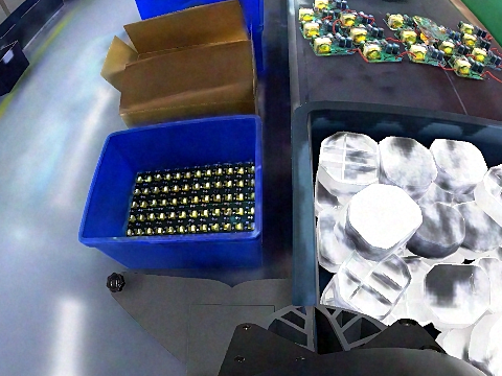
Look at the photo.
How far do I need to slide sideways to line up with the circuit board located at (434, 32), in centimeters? About 19.3 cm right.
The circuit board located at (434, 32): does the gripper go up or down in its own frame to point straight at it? It's up in the gripper's frame.
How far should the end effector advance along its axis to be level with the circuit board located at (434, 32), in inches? 9.0 in more.
